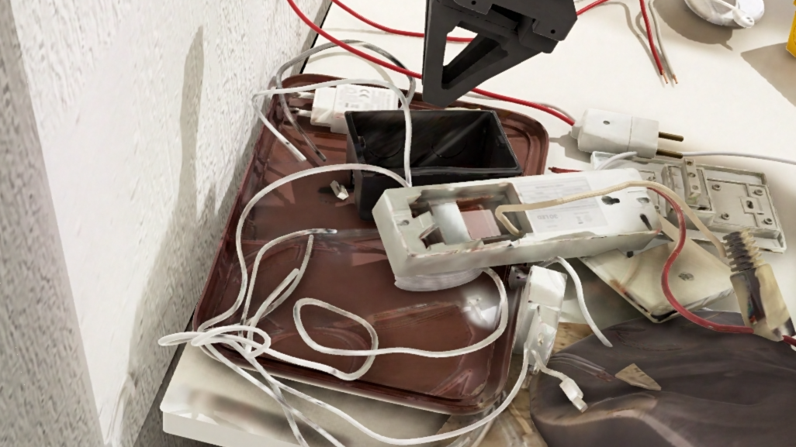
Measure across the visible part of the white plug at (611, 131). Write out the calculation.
Actual size ≈ 7.5 cm
Edges: (571, 128), (683, 138)
Size in the image = sqrt((683 - 571)^2 + (138 - 128)^2) = 112 px
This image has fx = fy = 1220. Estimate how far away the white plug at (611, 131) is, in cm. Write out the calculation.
Depth = focal length * actual size / size in the image = 1220 * 7.5 / 112 = 81.7 cm
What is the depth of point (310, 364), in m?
0.60
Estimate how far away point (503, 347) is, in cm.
66.1
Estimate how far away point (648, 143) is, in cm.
80.0
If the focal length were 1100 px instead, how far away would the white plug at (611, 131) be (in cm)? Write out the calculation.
Depth = focal length * actual size / size in the image = 1100 * 7.5 / 112 = 73.7 cm
